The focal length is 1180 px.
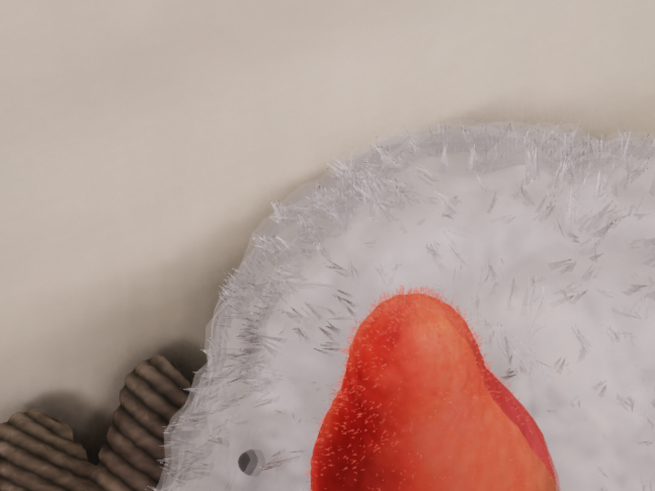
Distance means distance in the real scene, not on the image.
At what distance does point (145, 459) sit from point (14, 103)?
6.4 cm

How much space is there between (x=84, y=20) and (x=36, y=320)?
2.11 inches

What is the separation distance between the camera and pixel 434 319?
107 millimetres

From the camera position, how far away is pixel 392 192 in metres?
0.146

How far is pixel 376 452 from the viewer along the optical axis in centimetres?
11.3

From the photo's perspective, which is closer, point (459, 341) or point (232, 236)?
point (459, 341)

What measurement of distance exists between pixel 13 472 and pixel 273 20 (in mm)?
87

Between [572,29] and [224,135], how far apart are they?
0.061 meters

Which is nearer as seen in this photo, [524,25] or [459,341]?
[459,341]

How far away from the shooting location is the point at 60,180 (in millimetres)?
207

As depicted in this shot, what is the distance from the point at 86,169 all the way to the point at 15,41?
0.080 ft

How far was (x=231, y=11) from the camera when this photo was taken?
0.199 metres

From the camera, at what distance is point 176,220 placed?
207 millimetres

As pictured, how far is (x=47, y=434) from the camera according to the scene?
0.666ft

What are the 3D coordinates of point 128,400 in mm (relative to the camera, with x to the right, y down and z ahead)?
(-34, 26, 201)

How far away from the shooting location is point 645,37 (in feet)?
0.643

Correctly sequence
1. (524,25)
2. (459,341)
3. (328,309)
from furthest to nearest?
(524,25), (328,309), (459,341)

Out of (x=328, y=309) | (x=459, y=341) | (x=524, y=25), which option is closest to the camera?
(x=459, y=341)

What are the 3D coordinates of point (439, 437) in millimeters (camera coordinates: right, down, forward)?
(10, 18, 110)

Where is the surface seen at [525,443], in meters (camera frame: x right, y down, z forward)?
(0.020, 0.020, 0.118)

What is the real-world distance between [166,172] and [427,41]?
5.0cm

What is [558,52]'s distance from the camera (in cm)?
19.7
